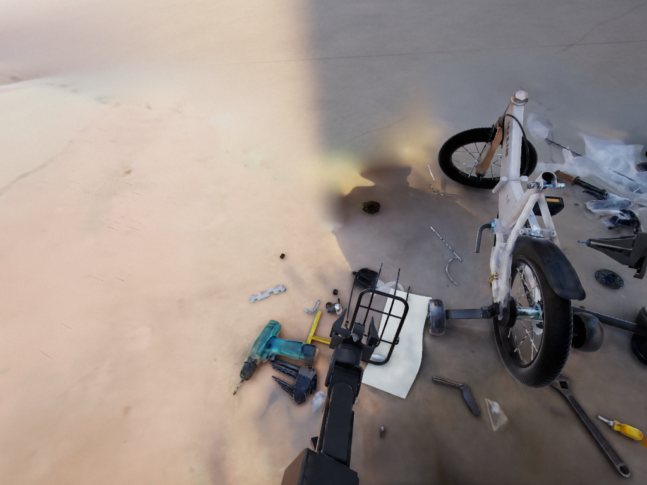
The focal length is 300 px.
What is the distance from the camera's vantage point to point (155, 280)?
1.11 m

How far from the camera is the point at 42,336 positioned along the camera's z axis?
1005 millimetres

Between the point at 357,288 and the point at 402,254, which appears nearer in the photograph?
the point at 357,288

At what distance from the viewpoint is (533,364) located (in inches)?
25.16

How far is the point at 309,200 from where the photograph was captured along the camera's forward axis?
1.33 meters

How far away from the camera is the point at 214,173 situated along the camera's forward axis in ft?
4.99

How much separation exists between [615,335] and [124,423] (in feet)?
4.60

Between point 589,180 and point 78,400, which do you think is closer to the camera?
point 78,400

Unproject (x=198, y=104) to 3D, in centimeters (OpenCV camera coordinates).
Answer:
(-86.0, -95.2, 204.9)

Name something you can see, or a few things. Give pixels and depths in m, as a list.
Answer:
- small plastic bag (493, 412): 0.751 m
- adjustable wrench (564, 388): 0.778 m
- teal cordless drill (262, 353): 0.865 m
- white bicycle (529, 259): 0.682 m
- large clear wrapping (596, 164): 1.288 m

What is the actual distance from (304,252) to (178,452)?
2.282 feet

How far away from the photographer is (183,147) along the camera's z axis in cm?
171.1

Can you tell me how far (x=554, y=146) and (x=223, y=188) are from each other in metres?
1.60

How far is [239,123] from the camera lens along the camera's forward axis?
6.032ft

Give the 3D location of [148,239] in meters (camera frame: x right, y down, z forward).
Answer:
(-0.742, -0.015, 1.258)

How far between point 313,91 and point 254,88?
44.7 cm

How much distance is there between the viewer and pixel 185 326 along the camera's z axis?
38.71 inches

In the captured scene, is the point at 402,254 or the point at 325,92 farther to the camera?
the point at 325,92
